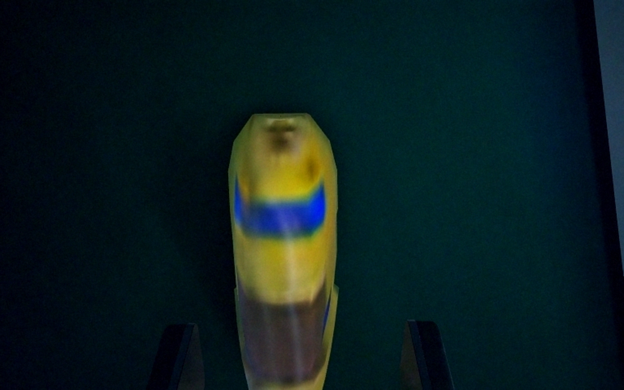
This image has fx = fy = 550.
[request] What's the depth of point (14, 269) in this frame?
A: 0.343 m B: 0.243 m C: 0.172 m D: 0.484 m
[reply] C
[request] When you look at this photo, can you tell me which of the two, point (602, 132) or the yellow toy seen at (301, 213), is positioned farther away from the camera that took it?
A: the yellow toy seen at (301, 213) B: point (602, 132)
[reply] B
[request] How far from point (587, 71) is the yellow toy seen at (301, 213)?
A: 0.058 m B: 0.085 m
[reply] B
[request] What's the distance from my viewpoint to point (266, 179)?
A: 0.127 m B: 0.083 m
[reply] A
